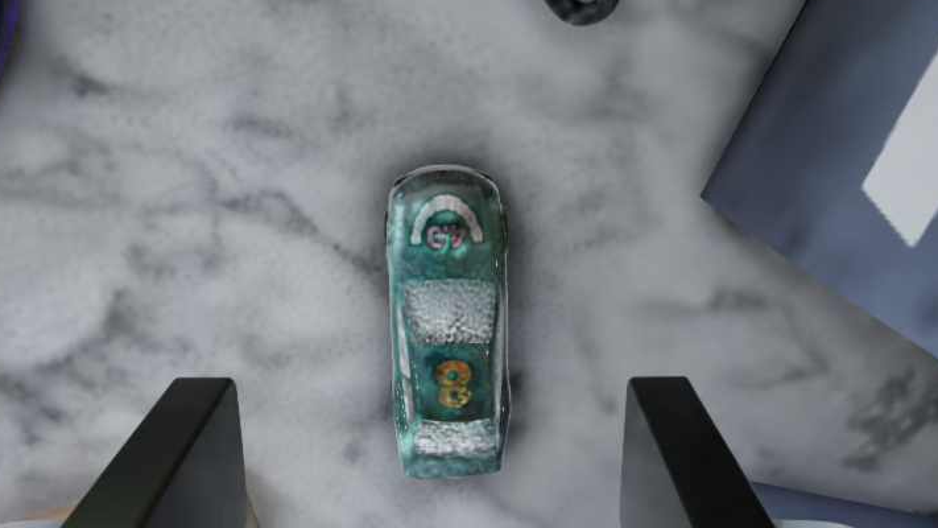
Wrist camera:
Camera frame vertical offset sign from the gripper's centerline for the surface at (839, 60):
Up.
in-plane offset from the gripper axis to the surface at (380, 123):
Left: 14mm, up: 29mm.
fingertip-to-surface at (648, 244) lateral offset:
Right: 45mm.
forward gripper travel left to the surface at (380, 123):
80mm.
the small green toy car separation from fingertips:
63mm.
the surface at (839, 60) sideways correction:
Right: 73mm.
